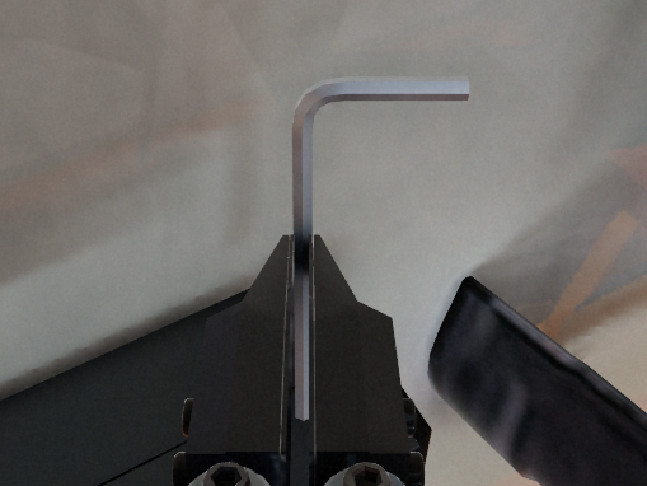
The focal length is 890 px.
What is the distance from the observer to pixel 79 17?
0.145 metres

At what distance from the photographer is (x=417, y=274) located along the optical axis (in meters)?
0.259

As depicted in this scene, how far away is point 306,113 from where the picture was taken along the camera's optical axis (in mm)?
144

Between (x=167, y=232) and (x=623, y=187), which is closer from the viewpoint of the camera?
(x=167, y=232)

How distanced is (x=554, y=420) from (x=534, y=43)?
111 millimetres

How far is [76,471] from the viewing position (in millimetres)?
190

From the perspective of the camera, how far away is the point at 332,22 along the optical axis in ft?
0.576

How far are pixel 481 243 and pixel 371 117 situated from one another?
0.080m

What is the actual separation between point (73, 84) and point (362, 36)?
62 mm

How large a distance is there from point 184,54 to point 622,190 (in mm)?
181

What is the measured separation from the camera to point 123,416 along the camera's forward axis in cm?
19.8

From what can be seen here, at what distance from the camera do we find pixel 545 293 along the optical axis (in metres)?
0.314

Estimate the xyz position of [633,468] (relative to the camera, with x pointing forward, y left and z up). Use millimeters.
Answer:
(245, -83, -60)

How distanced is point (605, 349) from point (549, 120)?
0.170 metres

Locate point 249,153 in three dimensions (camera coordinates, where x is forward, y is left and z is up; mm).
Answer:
(189, 16, 19)

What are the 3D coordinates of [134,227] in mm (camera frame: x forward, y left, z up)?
(185, 40, 3)

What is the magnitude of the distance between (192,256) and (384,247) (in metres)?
0.060

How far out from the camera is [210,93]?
0.562 ft

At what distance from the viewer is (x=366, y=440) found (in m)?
0.108
